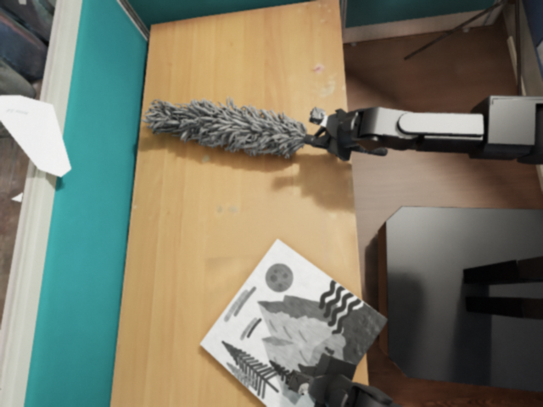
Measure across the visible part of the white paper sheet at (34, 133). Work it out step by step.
True size ~ 8.2 cm
Endpoints: (19, 145), (55, 117)
Size in pixels = sqrt((55 - 19)**2 + (145 - 117)**2) = 46 px
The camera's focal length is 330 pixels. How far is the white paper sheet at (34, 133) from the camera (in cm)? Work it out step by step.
Distance = focal length * true size / size in pixels = 330 * 8.2 / 46 = 58.8 cm
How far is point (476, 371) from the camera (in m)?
1.093
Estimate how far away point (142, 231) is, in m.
0.877
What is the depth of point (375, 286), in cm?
144.2
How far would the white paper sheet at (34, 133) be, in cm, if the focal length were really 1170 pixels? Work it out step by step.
Distance = focal length * true size / size in pixels = 1170 * 8.2 / 46 = 208.6 cm
